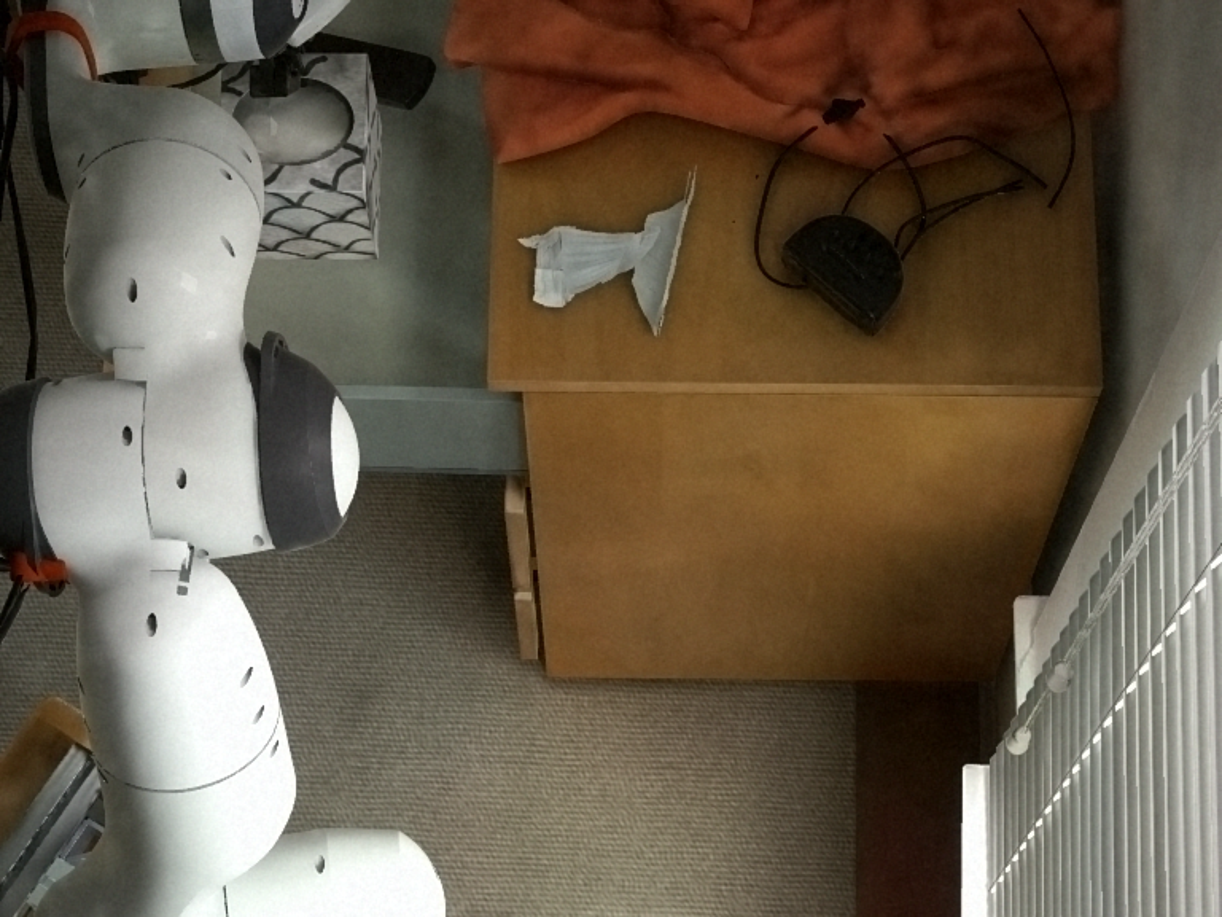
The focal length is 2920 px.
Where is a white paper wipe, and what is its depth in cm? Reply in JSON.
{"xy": [661, 238], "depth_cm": 231.7}
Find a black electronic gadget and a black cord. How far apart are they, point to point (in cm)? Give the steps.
Black electronic gadget: at (858, 274), depth ≈ 227.1 cm
Black cord: at (912, 174), depth ≈ 231.6 cm
Offset across the image ≈ 9.5 cm
Depth offset = 231.6 - 227.1 = 4.5 cm
Straight-line distance = √(offset across the image² + depth offset²) = √(9.5² + 4.5²) = 10.5 cm
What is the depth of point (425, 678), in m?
2.987
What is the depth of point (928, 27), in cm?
234.7
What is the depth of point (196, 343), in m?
1.620
